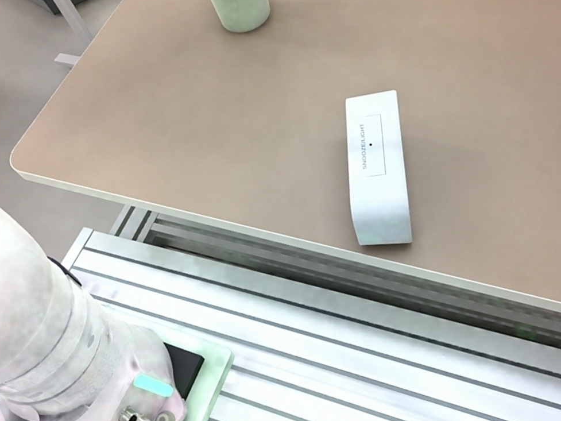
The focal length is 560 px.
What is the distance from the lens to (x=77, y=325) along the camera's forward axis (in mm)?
459

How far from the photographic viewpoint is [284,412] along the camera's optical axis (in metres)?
0.593

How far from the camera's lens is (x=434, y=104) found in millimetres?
584

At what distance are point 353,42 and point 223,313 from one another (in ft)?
1.173

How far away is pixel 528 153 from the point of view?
529mm

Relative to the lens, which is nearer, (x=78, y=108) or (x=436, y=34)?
(x=436, y=34)

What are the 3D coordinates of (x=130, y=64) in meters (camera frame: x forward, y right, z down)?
(0.726, -0.195, -0.190)

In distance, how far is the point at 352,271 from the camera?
69.5cm

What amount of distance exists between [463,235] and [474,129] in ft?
0.402

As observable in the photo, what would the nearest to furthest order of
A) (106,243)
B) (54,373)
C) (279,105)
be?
1. (54,373)
2. (279,105)
3. (106,243)

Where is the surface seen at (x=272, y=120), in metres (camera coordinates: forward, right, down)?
(0.621, -0.009, -0.100)

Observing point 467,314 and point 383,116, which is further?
point 467,314

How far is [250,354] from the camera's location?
63.5cm

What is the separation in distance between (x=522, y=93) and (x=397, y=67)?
136 millimetres

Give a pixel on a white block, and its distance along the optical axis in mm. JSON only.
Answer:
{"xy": [392, 216], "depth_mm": 458}

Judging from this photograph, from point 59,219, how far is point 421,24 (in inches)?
57.51

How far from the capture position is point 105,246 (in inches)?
30.07

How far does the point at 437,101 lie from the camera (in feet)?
1.921
